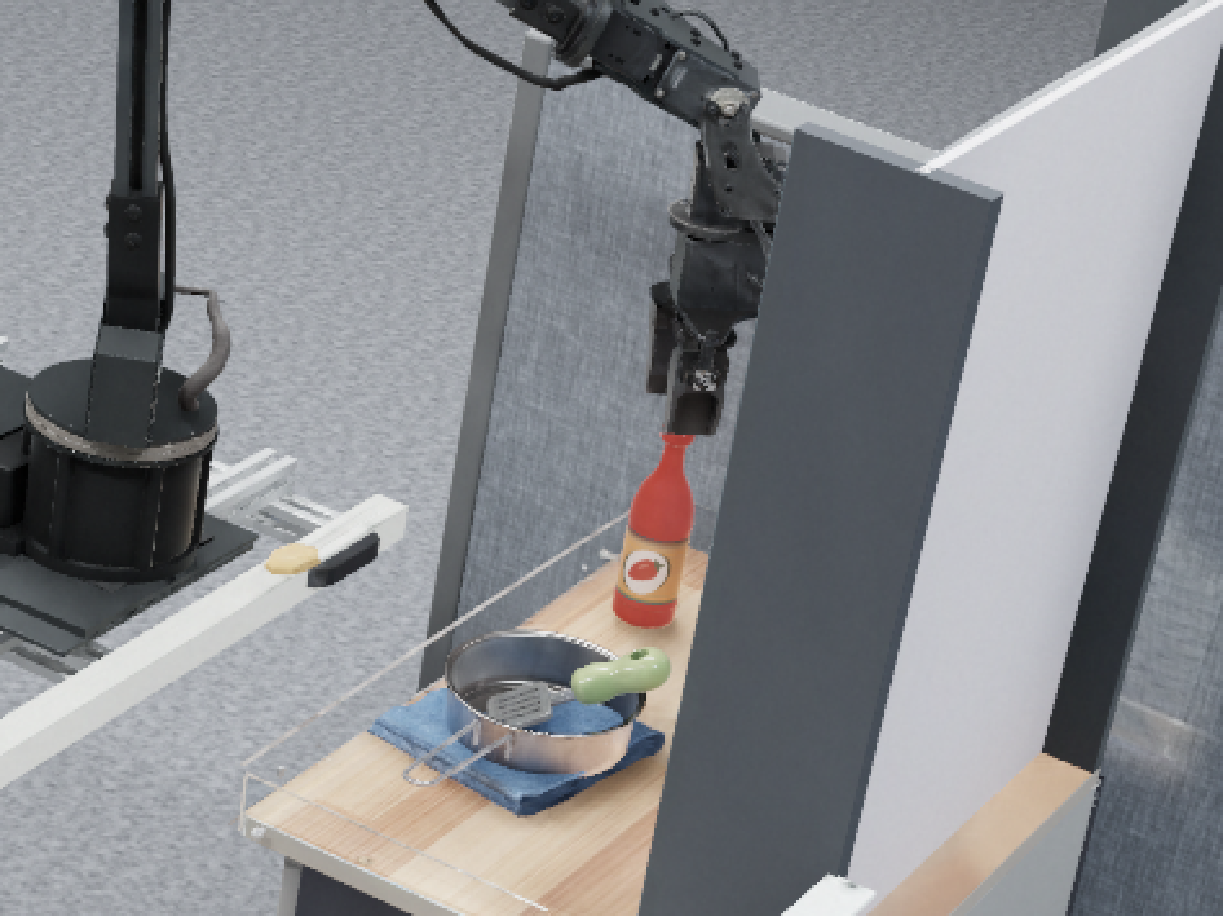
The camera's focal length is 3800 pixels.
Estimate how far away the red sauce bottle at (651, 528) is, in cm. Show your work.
Actual size ≈ 3.2 cm
Edge pixels: (628, 524), (689, 535)
Size in pixels = sqrt((689 - 628)^2 + (535 - 524)^2) = 62 px
Distance = focal length * actual size / size in pixels = 3800 * 3.2 / 62 = 196.1 cm
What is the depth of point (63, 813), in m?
2.828
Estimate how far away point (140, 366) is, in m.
1.831
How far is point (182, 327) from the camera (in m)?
3.605
